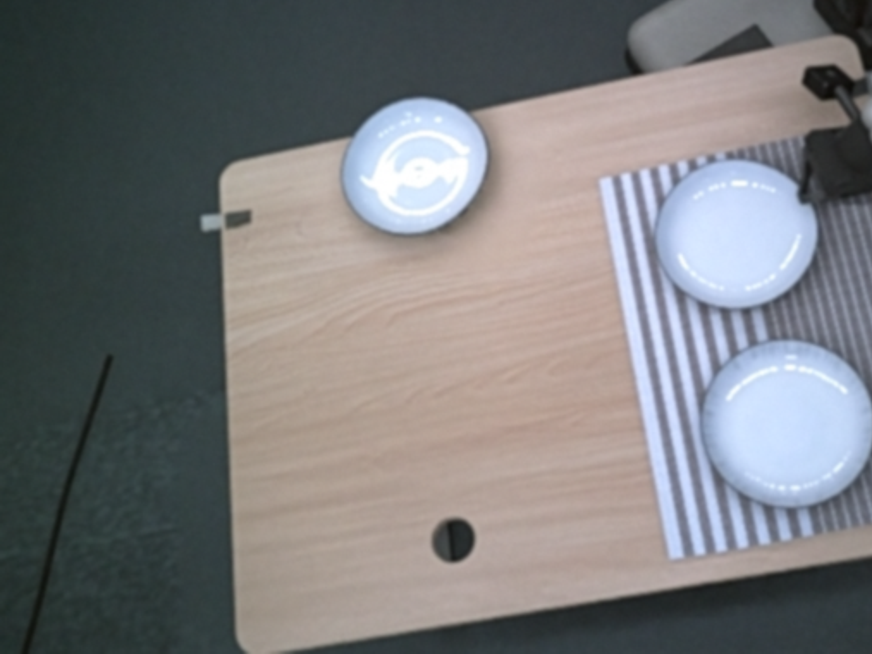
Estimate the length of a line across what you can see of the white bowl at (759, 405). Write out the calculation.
Physical span ≈ 17.9 cm
Opposite edges: (787, 339), (787, 509)
Span in the image = 509 − 339 = 170 px
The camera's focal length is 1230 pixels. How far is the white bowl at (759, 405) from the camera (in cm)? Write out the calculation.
Distance = focal length × physical span ÷ span in the image = 1230 × 17.9 ÷ 170 = 129.5 cm
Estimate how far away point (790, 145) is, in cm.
142.9
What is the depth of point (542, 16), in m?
2.34
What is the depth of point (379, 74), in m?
2.36
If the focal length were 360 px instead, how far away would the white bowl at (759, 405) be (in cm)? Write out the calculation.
Distance = focal length × physical span ÷ span in the image = 360 × 17.9 ÷ 170 = 37.9 cm
